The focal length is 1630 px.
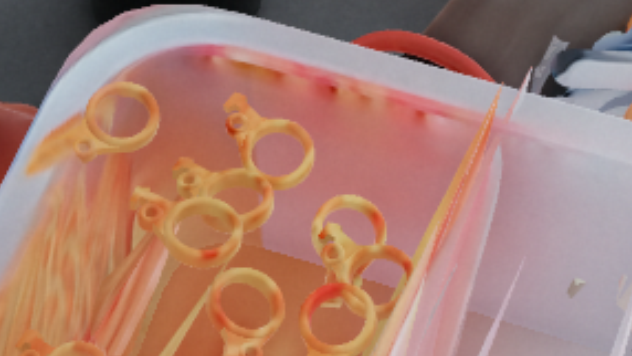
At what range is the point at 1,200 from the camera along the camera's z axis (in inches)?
19.95

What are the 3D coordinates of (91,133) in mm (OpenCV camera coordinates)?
(-72, -14, 522)

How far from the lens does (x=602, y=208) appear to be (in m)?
0.533

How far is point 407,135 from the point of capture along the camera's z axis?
1.763 ft

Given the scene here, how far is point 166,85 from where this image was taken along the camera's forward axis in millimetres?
544

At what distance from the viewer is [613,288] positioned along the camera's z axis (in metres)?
0.559

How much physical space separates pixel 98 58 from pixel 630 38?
21.6cm

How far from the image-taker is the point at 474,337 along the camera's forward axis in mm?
583

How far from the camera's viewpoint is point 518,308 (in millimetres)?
582

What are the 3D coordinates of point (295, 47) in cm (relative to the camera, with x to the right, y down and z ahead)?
(-0.7, -4.3, 53.9)

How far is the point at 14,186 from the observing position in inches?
20.05

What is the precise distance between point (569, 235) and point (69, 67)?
175 millimetres

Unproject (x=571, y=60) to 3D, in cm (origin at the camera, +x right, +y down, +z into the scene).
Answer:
(9.7, -4.5, 61.9)

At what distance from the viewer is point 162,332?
58.1 centimetres
